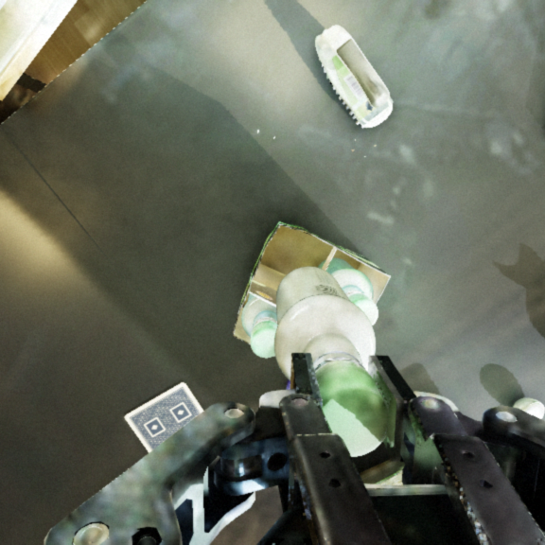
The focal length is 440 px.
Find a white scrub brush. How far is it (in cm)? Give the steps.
Location: (353, 84)
Opposite edges: (322, 32), (382, 121)
Size in pixels = sqrt((382 - 322)^2 + (121 - 32)^2) = 107 px
Physical size ≈ 10.3 cm
Depth = focal length * physical size / size in pixels = 440 * 10.3 / 107 = 42.4 cm
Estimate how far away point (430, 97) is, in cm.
46.8
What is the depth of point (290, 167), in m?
0.483
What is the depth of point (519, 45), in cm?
45.8
